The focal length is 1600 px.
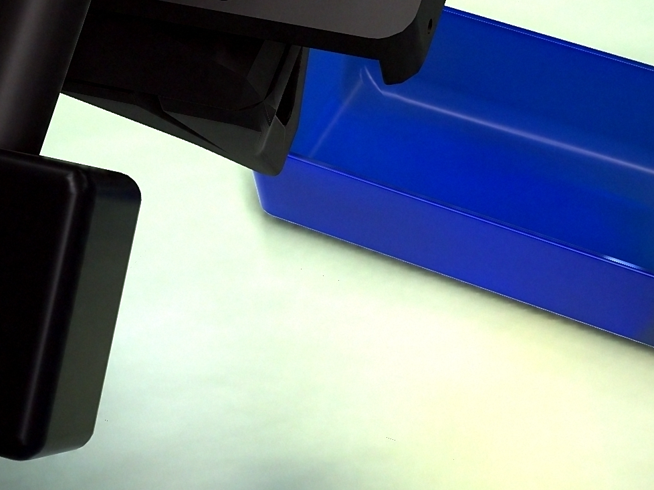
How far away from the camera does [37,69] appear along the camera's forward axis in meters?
0.229

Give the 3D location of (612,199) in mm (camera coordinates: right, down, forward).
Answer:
(85, -14, 476)

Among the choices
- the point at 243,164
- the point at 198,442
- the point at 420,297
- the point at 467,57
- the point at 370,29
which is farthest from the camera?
the point at 467,57

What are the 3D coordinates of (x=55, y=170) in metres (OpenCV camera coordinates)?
(-0.037, -0.010, 0.218)

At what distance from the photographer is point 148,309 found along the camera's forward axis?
0.456 m

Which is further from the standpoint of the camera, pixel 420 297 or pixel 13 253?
pixel 420 297

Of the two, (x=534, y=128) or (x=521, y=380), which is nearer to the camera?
(x=521, y=380)

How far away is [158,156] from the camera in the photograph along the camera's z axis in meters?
0.496

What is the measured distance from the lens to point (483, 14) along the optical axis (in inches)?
21.06

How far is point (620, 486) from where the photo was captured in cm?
41.4

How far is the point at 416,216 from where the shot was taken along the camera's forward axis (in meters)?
0.441

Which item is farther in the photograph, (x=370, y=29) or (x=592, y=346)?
(x=592, y=346)

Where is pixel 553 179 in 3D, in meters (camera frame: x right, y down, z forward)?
(0.068, -0.020, 0.482)

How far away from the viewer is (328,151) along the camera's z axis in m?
0.491

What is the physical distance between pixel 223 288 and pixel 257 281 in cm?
1.0

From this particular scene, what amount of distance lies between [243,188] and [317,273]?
0.135ft

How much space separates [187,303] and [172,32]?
19.7cm

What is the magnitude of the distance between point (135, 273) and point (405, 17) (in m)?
0.235

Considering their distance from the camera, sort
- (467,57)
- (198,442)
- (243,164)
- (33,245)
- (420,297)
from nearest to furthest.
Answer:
(33,245) → (243,164) → (198,442) → (420,297) → (467,57)

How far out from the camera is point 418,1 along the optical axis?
24.5 centimetres

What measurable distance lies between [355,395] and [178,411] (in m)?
0.048

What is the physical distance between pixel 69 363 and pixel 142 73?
7.0cm

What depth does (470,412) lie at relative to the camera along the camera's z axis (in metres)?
0.430
